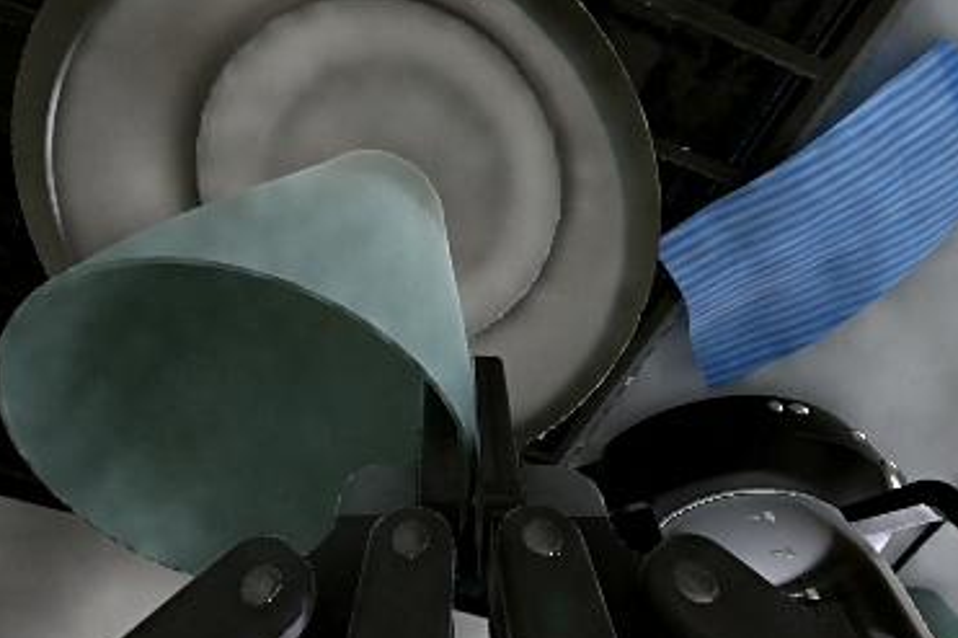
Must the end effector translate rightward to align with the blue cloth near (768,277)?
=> Yes.
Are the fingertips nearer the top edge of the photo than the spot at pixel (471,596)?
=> Yes.
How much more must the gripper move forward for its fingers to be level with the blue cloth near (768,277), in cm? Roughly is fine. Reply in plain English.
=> The axial distance from the jaws to the blue cloth near (768,277) is 14cm.
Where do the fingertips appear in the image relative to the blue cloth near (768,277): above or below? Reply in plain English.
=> In the image, the fingertips are below the blue cloth near (768,277).
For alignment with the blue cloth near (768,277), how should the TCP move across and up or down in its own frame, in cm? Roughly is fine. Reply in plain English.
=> Aligning the claw with the blue cloth near (768,277) in the end effector's frame takes 17cm right and 5cm down.
